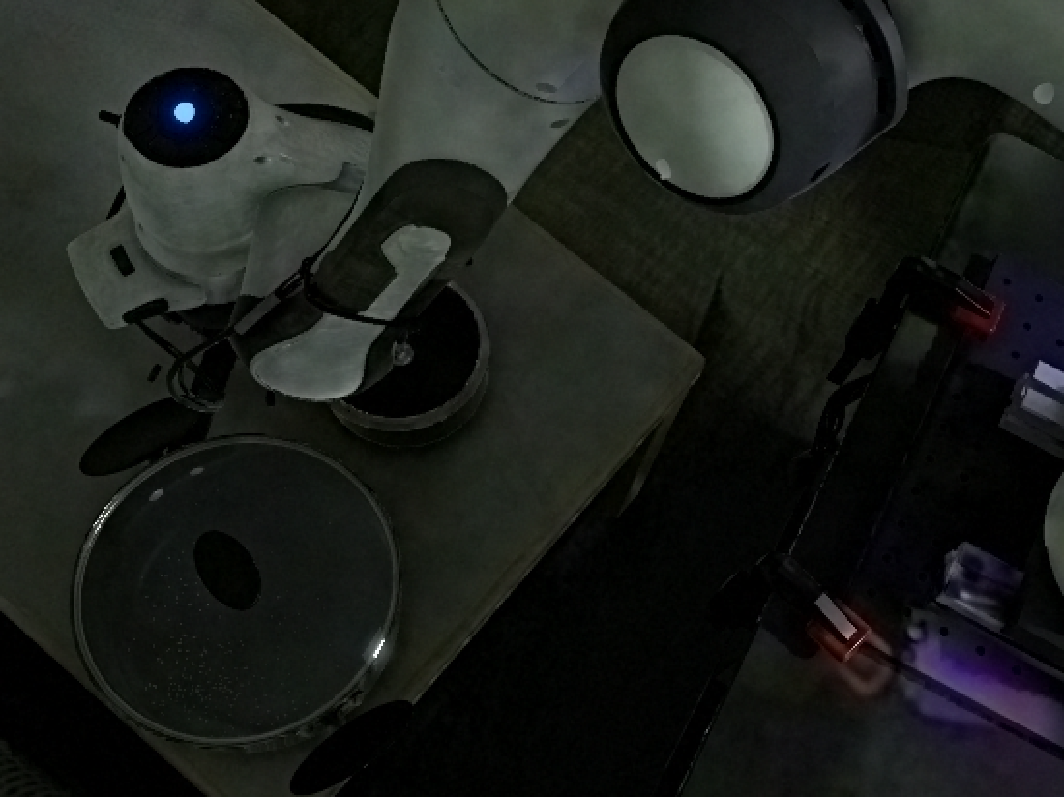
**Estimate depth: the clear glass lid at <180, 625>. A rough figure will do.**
34 inches

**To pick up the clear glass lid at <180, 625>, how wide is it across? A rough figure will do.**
9 inches

